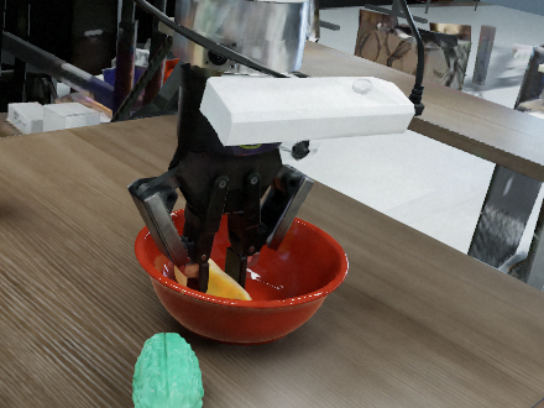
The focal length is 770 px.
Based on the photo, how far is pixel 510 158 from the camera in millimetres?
630

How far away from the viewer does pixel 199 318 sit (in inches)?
21.06

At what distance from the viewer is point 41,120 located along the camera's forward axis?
2.171 m

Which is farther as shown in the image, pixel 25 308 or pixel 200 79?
pixel 25 308

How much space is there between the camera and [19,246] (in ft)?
2.153

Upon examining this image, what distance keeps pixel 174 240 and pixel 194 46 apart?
13.2 centimetres

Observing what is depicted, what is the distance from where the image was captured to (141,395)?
45.1 centimetres

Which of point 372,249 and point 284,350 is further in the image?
point 372,249

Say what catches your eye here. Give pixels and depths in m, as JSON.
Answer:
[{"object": "green toy bitter gourd", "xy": [171, 376], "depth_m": 0.454}]

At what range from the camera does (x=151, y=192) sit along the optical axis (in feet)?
1.669

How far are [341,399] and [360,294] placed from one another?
0.145 meters

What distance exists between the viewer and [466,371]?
1.852 ft

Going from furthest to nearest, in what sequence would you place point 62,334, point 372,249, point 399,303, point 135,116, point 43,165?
point 135,116, point 43,165, point 372,249, point 399,303, point 62,334

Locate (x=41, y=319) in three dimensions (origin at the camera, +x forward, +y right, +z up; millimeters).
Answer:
(563, -164, -82)

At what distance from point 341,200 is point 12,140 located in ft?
1.226

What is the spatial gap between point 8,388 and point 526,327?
40.0cm

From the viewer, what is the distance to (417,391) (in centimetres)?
53.6

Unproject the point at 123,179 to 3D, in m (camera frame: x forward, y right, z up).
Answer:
(0.811, -0.155, 0.025)
